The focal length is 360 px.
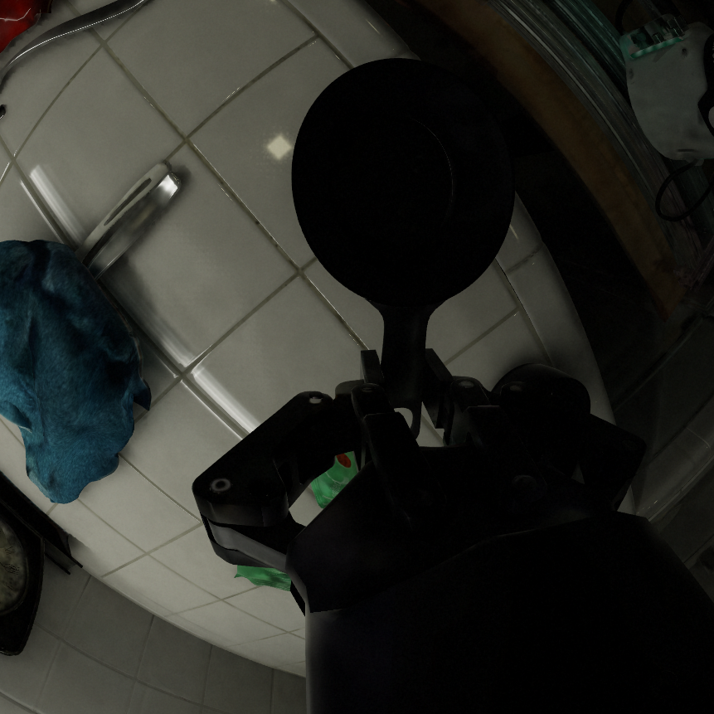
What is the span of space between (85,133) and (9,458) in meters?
0.347

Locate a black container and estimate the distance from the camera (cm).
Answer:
(414,229), 17.3 cm

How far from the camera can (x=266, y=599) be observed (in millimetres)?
358

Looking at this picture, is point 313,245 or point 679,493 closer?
point 313,245

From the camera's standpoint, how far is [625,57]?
8.65 inches

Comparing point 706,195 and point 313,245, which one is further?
point 706,195

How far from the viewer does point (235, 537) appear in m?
0.080

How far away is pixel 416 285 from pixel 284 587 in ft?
1.112

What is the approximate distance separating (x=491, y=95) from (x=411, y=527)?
1.199m

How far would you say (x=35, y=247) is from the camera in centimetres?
15.9

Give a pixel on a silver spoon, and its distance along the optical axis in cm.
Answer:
(1, 110), 13.4 cm

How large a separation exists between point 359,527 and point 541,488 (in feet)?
0.139

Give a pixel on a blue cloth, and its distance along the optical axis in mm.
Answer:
(92, 360), 198 mm

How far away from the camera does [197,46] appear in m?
0.150

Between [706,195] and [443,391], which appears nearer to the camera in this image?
[443,391]

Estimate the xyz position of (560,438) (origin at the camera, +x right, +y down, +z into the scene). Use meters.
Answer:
(0.069, 0.028, 0.109)

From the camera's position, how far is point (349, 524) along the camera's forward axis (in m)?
0.075

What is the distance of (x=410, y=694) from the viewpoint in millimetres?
28

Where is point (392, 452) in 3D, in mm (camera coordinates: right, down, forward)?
(9, 24, 88)

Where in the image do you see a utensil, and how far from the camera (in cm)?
(114, 244), 18.5 cm

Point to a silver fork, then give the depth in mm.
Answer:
[124, 6], 122 mm

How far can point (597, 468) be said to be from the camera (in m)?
0.086
